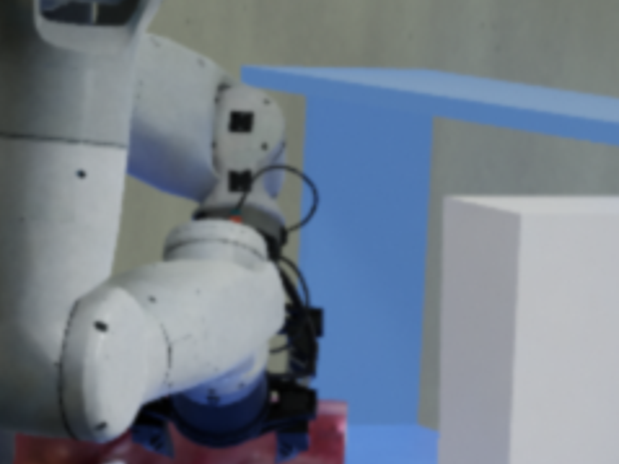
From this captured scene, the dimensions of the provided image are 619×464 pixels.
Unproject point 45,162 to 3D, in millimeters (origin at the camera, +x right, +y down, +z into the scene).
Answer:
(-166, -44, 2478)

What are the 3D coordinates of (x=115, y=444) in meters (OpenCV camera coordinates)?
(-0.153, 0.168, 3.106)

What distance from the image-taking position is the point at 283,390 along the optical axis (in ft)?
9.78

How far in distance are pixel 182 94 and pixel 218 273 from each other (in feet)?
1.85

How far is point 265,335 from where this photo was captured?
2.78 metres

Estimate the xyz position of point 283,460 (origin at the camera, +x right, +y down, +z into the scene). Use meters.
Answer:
(-0.020, 0.176, 3.044)

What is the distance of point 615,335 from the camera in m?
2.96

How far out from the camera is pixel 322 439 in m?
3.10

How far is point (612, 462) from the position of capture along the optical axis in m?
2.97

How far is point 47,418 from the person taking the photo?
8.214 ft

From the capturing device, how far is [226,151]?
3.30m

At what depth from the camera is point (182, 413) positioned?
2943 mm

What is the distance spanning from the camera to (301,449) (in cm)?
299.8
